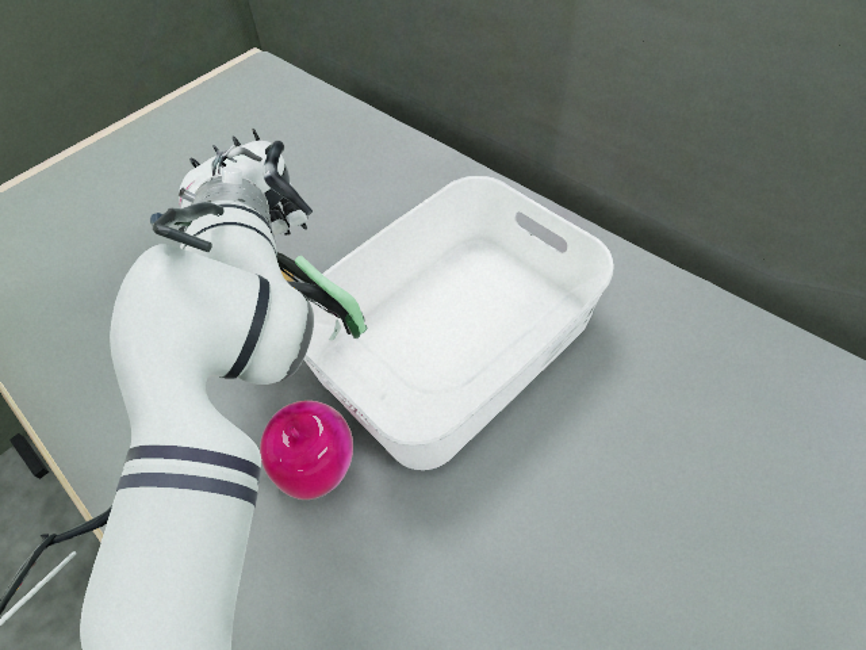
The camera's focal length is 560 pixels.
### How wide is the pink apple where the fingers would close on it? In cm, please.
Roughly 7.7 cm.

